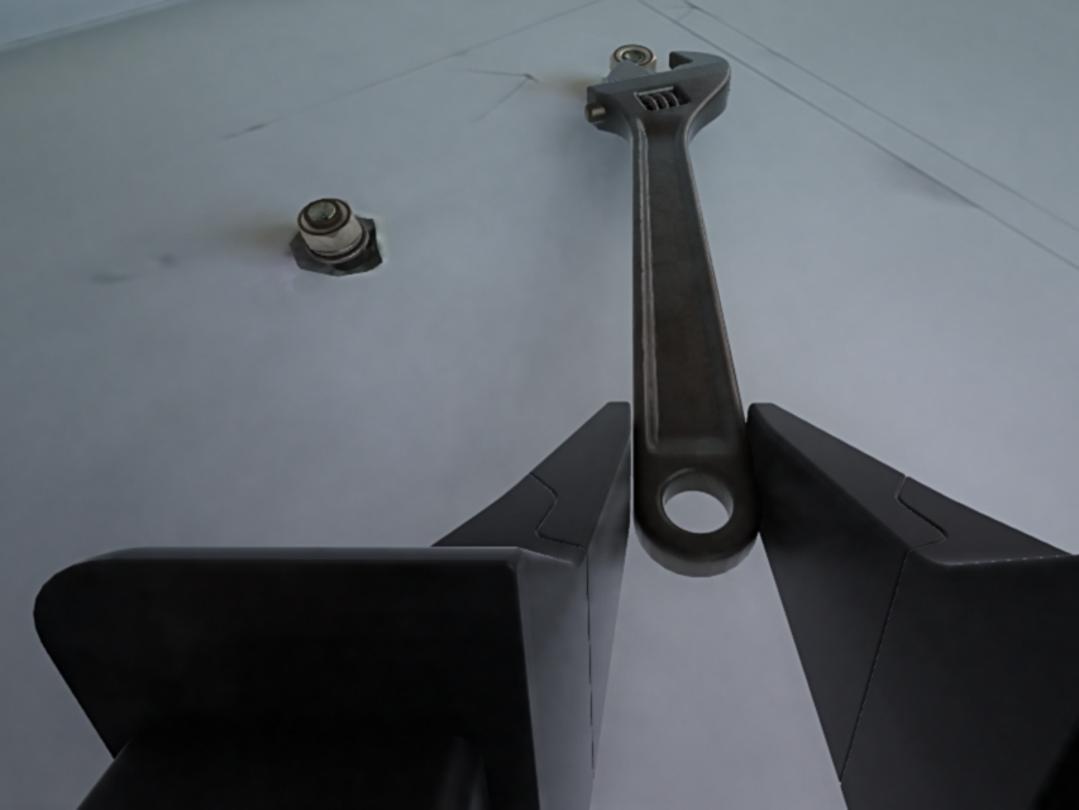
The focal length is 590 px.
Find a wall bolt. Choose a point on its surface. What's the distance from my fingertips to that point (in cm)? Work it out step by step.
Where the fingertips would meet: pixel (676, 430), depth ~ 10.9 cm
Wall bolt: pixel (345, 262), depth ~ 19.0 cm
Ahead = object depth - fingertip depth = 19.0 - 10.9 = 8.1 cm
Right of the fingertips ~ -9.8 cm
Down from the fingertips ~ -5.0 cm
Straight-line distance = sqrt(ahead**2 + right**2 + down**2) = sqrt(8.1**2 + (-9.8)**2 + (-5.0)**2) = 13.7 cm
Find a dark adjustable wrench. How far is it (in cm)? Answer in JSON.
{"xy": [686, 423], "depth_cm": 10.8}
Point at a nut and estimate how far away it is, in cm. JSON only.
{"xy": [345, 236], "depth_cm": 18.1}
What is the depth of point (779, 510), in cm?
8.9
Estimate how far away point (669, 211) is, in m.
0.153
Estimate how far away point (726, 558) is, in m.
0.090
